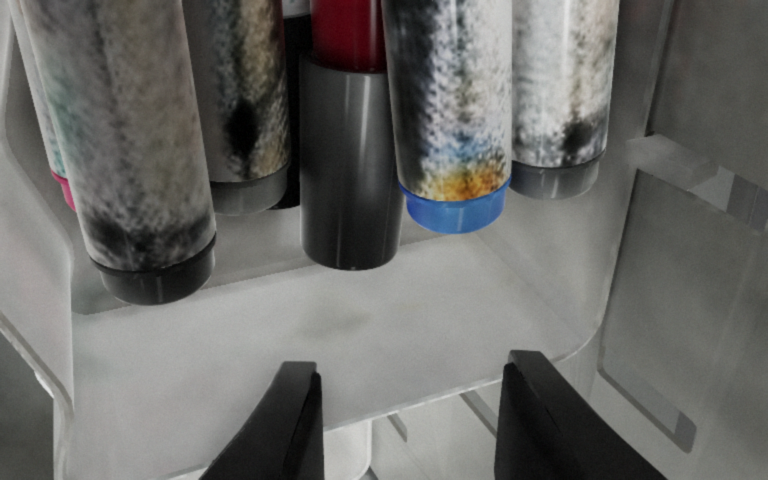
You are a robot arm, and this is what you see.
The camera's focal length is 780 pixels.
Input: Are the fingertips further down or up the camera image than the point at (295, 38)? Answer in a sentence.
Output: The fingertips are further down in the camera image.
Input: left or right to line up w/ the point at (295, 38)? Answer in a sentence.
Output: For the point at (295, 38), it's left.
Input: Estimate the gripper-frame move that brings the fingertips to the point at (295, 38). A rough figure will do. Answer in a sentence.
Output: Measured from the fingertips in the tool frame, the point at (295, 38) lies 1 inch to the left, 2 inches up and 1 inch forward.
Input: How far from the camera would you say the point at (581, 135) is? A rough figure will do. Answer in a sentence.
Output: Its depth is about 4 inches.
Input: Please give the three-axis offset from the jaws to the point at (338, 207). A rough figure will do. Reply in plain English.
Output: 0 inches to the left, 1 inch up and 0 inches forward to reach the point at (338, 207).
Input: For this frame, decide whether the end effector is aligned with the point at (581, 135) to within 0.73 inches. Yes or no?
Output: no
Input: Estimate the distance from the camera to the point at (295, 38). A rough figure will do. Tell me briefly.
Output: Depth: 4 inches.
